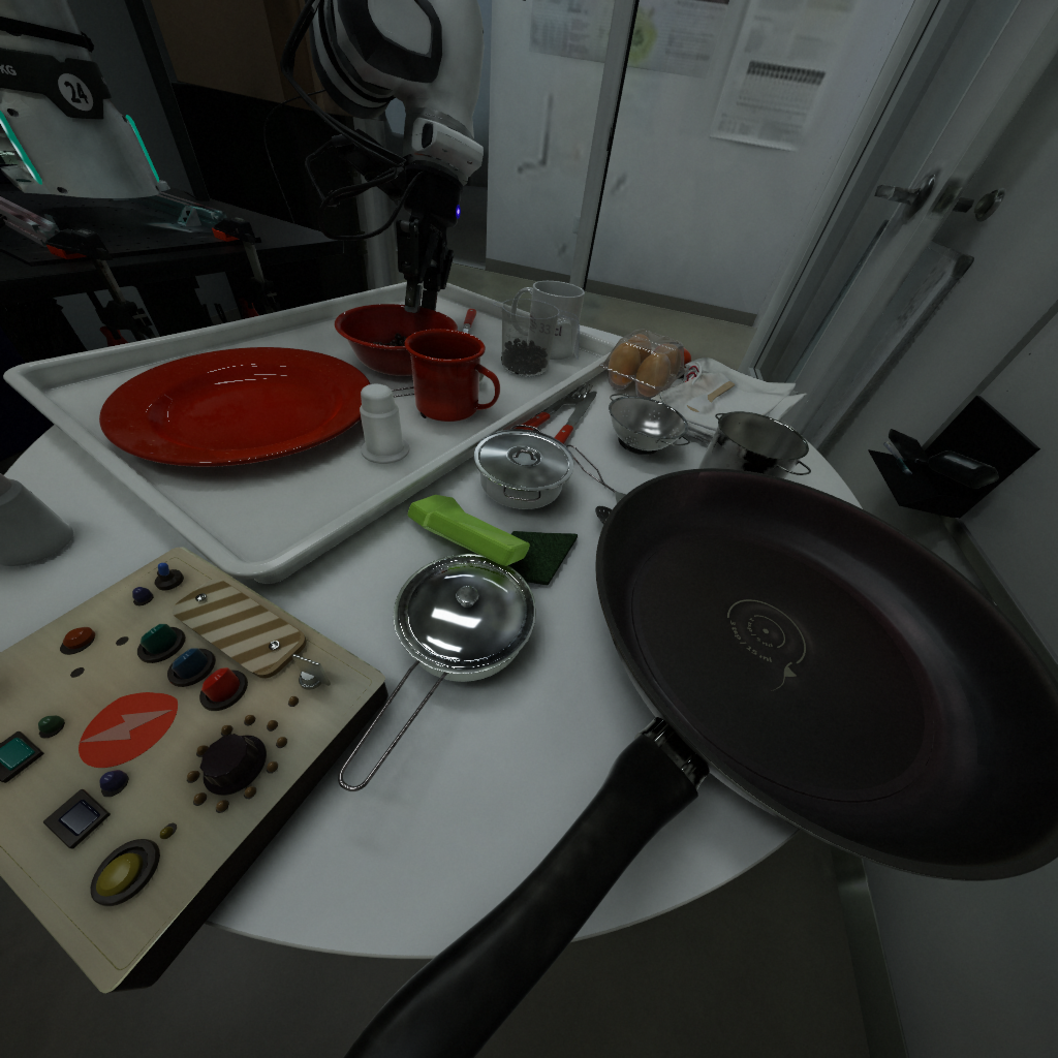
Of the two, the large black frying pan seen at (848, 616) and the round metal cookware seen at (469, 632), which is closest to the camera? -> round metal cookware
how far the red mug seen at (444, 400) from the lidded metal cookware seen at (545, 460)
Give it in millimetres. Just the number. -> 161
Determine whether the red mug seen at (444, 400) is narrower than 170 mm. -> yes
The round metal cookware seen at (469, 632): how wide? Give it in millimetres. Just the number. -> 95
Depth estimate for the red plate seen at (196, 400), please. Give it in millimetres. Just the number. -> 479
